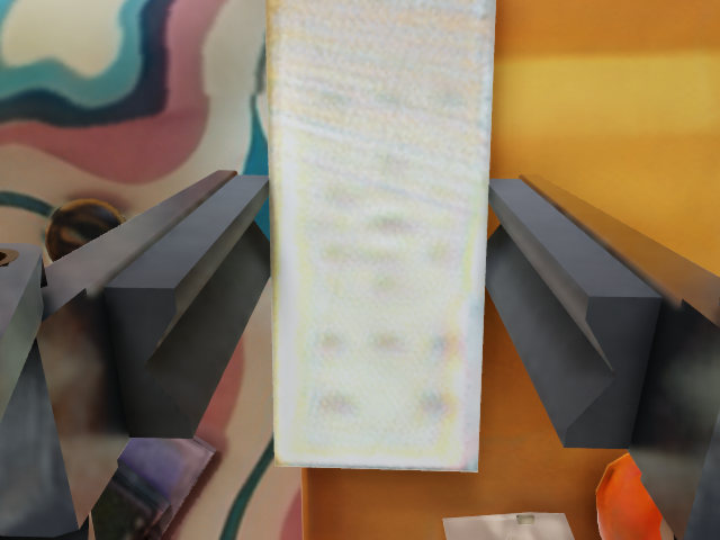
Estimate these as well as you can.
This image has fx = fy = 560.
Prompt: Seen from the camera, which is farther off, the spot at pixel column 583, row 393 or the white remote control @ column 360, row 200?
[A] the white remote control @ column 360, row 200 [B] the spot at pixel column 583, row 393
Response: [A]

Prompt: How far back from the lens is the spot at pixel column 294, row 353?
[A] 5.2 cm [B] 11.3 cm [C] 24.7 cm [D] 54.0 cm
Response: [B]

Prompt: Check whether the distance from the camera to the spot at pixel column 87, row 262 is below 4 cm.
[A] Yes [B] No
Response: [B]

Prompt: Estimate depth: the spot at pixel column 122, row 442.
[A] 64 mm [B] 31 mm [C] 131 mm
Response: [A]

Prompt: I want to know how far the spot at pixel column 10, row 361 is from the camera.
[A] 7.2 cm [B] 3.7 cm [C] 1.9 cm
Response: [B]

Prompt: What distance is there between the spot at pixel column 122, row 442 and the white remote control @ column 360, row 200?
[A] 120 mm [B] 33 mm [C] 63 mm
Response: [C]

